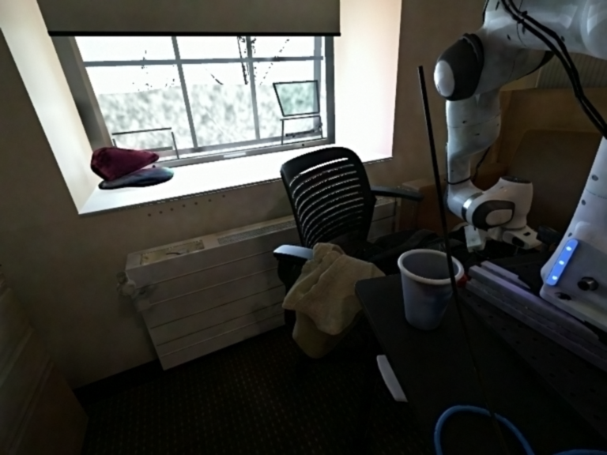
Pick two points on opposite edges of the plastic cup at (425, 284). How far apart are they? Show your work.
Real size ~ 12.0 cm
Opposite edges: (420, 249), (432, 329)
Size in the image = sqrt((432 - 420)**2 + (329 - 249)**2) = 81 px
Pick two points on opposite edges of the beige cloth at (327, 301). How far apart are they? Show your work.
Real size ~ 18.4 cm
Opposite edges: (294, 283), (358, 319)
Size in the image = sqrt((358 - 294)**2 + (319 - 283)**2) = 73 px
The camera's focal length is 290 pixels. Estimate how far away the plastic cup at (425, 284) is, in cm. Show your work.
Depth = focal length * real size / size in the image = 290 * 12.0 / 81 = 43.0 cm
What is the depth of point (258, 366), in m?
1.233
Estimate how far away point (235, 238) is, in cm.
104.8
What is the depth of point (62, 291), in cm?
95.4
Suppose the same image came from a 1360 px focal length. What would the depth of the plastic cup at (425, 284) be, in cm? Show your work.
Depth = focal length * real size / size in the image = 1360 * 12.0 / 81 = 201.5 cm
